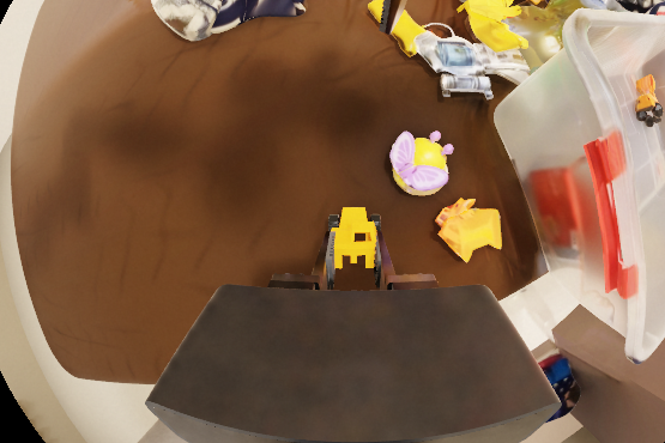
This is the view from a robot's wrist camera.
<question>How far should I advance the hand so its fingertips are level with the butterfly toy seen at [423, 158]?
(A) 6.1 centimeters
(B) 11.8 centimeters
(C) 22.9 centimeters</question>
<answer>A</answer>
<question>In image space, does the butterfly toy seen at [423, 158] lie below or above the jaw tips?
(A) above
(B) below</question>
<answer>A</answer>
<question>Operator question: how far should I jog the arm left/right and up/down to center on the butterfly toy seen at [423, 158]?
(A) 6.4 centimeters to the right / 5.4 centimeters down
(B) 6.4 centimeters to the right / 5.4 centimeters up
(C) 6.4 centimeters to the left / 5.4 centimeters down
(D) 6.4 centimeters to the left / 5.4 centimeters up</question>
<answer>B</answer>
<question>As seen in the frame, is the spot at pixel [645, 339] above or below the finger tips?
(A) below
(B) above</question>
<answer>A</answer>
